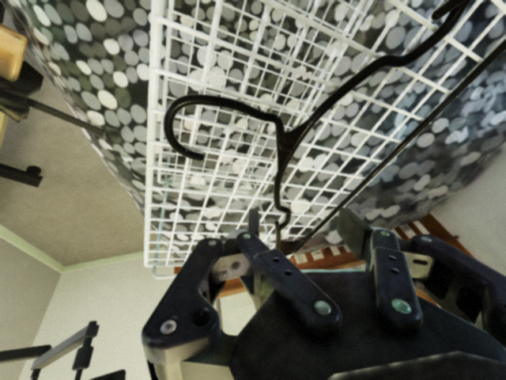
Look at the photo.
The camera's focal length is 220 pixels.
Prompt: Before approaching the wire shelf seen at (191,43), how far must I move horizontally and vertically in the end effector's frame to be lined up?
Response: left by 11.4 cm, up by 16.7 cm

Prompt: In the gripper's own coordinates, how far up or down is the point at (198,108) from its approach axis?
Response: up by 8.0 cm

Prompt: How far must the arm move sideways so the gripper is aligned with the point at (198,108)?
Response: left by 7.3 cm

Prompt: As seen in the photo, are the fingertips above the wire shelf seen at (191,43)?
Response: no

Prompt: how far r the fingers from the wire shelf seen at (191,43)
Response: 27.2 cm

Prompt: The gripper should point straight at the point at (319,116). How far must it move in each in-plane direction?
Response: right by 2.0 cm, up by 7.4 cm

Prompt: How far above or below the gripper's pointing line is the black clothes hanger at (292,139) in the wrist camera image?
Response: up by 5.5 cm

